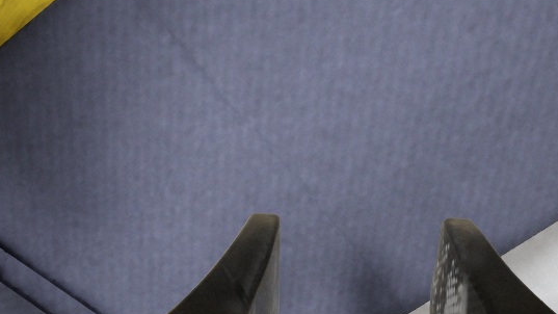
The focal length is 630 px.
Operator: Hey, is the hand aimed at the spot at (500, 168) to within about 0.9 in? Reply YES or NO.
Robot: NO.
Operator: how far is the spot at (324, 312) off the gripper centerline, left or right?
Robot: 0.3 in to the left, roughly.
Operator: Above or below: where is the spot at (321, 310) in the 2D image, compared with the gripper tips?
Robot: The spot at (321, 310) appears below the gripper tips in the 2D image.
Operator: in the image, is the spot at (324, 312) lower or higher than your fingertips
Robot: The spot at (324, 312) is lower in the image.
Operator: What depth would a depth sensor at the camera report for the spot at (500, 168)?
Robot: I'd say 6.6 in.
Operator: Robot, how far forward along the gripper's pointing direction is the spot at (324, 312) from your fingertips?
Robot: Around 1.5 in forward.
